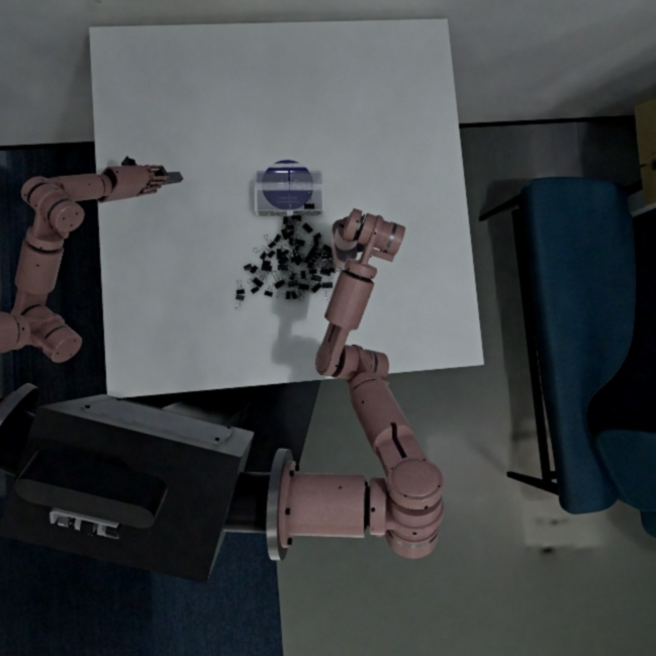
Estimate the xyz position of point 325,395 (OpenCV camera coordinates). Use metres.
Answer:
(-0.006, 0.250, 2.096)

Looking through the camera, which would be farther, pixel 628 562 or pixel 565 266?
pixel 628 562

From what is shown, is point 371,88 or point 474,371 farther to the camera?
point 474,371

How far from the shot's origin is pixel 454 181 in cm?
139.9

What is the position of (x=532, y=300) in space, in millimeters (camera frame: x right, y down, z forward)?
(658, -89, 1788)

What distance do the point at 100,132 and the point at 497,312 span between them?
150.6 cm

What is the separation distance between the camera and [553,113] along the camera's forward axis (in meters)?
2.13

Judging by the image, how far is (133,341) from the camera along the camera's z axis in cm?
132.9

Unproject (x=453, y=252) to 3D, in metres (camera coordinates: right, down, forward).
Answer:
(0.314, -0.190, 1.389)

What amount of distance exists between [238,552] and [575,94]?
6.706 feet

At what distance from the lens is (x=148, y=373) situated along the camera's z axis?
1327 millimetres

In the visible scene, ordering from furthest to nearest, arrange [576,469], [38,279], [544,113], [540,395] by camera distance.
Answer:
[544,113]
[540,395]
[576,469]
[38,279]

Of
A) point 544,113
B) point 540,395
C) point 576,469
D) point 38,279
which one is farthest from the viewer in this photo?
point 544,113

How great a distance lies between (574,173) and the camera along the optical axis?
7.237 ft

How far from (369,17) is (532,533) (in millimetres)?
1842

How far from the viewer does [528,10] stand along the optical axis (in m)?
1.44

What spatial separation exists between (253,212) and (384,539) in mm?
1332

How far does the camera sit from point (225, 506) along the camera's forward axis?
2.643 feet

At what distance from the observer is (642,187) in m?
1.67

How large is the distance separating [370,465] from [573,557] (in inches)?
33.29

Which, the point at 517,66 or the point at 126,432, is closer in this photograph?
the point at 126,432

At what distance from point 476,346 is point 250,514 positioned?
2.450 feet

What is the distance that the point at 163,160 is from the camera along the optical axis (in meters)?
1.36
